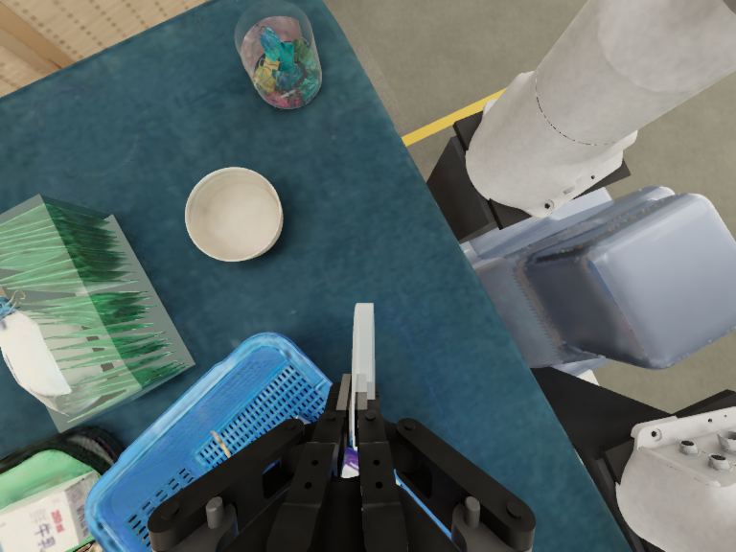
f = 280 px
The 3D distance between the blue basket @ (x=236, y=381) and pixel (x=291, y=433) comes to 227 mm.
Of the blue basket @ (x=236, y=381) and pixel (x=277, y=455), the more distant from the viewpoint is the blue basket @ (x=236, y=381).
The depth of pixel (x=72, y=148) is 403 mm.
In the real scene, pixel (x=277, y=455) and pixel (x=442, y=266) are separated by 327 mm, point to point.
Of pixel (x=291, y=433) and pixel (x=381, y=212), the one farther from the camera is pixel (x=381, y=212).
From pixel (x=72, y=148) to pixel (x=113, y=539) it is 498 mm.
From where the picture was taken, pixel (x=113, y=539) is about 273 mm away.
